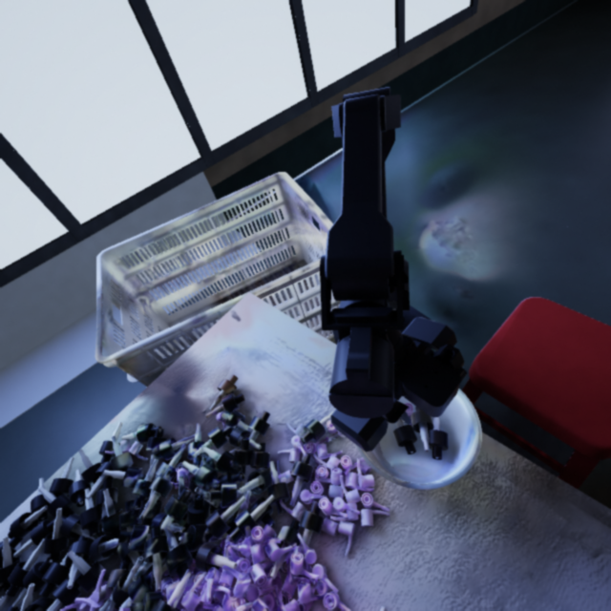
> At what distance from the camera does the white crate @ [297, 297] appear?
0.900 m
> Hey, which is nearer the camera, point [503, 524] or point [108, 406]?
point [503, 524]
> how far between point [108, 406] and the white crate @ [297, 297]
0.813 m
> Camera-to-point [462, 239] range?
1.334 m
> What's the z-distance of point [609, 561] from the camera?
0.405 m
